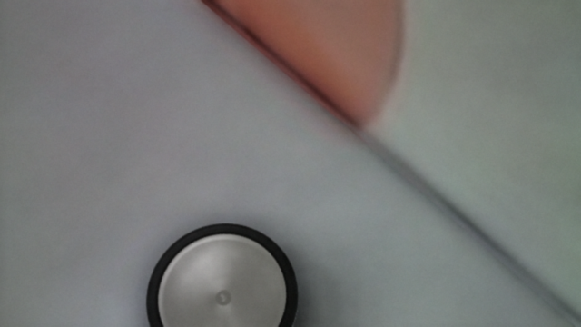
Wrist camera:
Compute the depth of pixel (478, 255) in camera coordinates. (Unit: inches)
6.4 in.

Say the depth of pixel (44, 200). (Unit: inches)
Somewhere near 6.6 in.

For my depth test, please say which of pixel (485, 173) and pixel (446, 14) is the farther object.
Pixel (485, 173) is farther.

